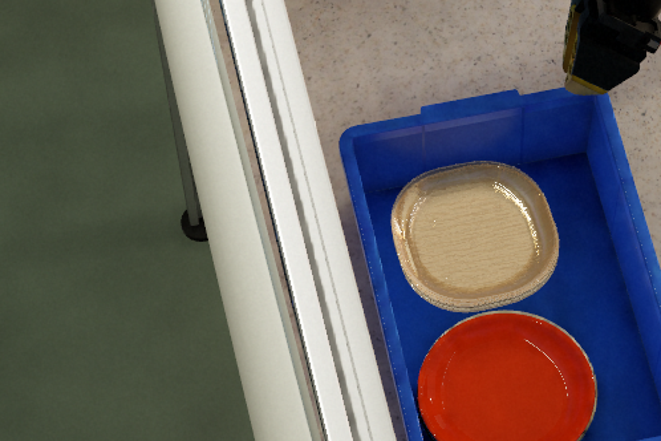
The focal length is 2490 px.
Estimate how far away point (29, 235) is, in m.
3.14
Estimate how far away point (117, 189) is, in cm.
316.9
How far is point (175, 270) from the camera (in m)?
3.11
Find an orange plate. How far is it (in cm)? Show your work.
Pixel: (532, 403)
Endpoints: (418, 406), (591, 371)
Size in pixels = sqrt((591 - 418)**2 + (406 - 371)**2) = 177 px
Physical size ~ 15.2 cm
Depth = focal length * physical size / size in pixels = 2490 * 15.2 / 177 = 213.8 cm
